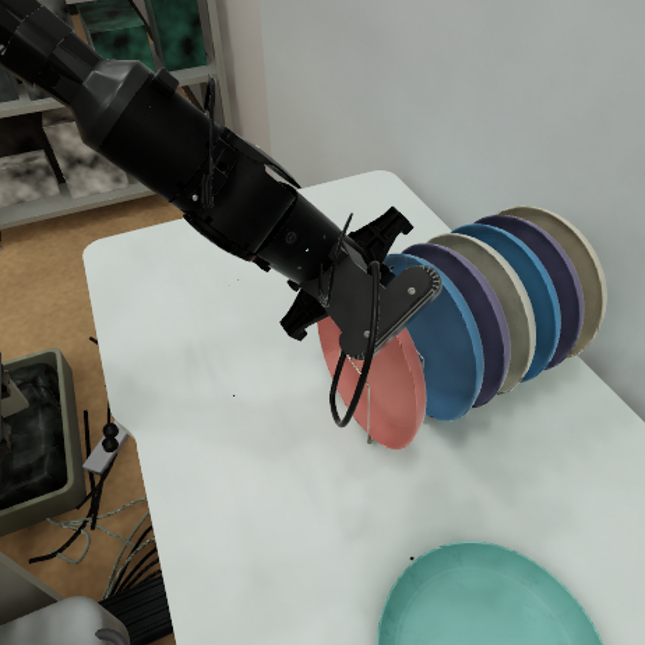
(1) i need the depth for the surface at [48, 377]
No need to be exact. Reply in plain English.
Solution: Depth: 149 centimetres.
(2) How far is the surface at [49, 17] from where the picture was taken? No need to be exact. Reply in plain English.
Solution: Roughly 26 centimetres from the viewpoint.
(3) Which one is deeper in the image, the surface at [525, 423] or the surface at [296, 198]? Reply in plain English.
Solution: Looks like the surface at [525, 423].
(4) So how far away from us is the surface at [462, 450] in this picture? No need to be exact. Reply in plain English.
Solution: 60 centimetres from the camera.
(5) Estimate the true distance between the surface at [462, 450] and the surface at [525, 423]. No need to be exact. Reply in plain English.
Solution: About 9 centimetres apart.
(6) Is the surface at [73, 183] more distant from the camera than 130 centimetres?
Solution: yep
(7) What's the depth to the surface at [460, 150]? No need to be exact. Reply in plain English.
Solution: It's about 83 centimetres away.
